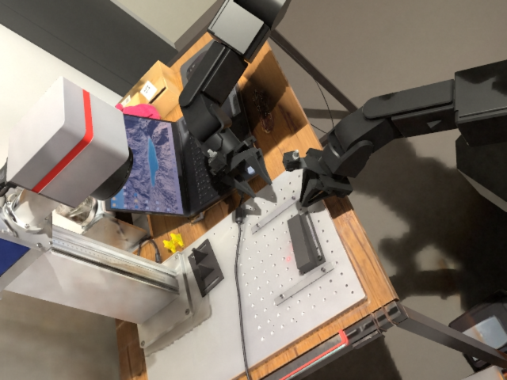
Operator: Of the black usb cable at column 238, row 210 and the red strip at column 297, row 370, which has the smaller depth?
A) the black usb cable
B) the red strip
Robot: B)
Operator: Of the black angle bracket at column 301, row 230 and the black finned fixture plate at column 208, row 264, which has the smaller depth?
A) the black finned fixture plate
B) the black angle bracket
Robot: B)
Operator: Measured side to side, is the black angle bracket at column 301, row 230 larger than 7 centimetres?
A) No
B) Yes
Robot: A)
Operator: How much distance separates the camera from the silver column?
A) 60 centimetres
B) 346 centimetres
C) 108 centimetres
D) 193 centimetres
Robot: C)
